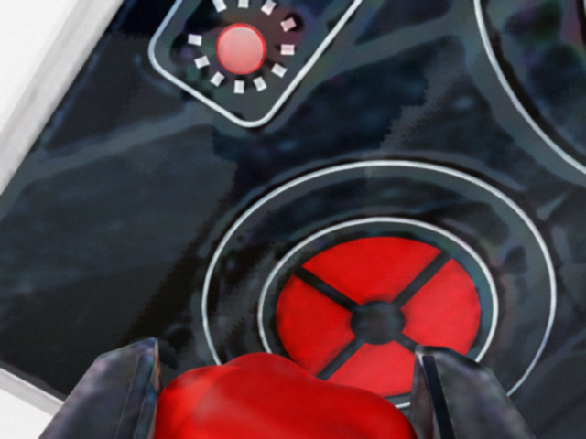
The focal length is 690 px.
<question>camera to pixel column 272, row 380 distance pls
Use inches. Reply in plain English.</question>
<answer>Pixel column 272, row 380 sits 4.0 in from the camera.</answer>
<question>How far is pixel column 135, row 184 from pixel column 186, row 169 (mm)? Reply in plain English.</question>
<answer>The real-world distance between pixel column 135, row 184 and pixel column 186, row 169 is approximately 14 mm.</answer>
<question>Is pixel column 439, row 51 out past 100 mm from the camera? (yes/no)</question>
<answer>yes</answer>
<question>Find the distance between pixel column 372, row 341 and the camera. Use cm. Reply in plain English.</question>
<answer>In camera coordinates, pixel column 372, row 341 has a depth of 19.9 cm.</answer>
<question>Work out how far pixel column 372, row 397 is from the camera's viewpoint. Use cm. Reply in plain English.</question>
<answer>Seen from the camera, pixel column 372, row 397 lies at a depth of 10.2 cm.</answer>
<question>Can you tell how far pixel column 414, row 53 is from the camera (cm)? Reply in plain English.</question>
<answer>Looking through the camera, pixel column 414, row 53 is about 16.0 cm away.</answer>
